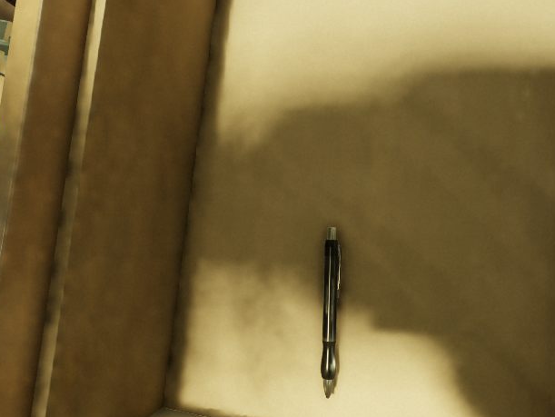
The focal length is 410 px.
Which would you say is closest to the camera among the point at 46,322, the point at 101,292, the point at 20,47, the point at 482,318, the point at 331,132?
the point at 20,47

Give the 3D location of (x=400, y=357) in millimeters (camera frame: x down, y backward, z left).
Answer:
(125, -341, -103)

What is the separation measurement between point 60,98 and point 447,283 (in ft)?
1.013

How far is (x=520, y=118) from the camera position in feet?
1.100

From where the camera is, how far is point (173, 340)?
1.279 feet

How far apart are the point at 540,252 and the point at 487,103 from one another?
0.427ft

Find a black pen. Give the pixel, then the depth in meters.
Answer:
(330, 370), 0.339 meters

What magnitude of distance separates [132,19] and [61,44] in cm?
6.1

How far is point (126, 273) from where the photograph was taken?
1.021ft

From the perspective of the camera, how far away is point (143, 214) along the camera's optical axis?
326mm

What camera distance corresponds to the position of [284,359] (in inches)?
14.31

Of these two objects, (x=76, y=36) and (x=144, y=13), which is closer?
(x=76, y=36)

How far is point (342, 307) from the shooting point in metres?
0.356

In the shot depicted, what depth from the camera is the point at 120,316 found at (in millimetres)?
309

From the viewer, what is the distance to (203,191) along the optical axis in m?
0.396

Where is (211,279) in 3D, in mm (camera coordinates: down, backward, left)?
(66, -386, 61)

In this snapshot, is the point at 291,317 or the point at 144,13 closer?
the point at 144,13

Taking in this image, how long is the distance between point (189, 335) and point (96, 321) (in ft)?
0.389
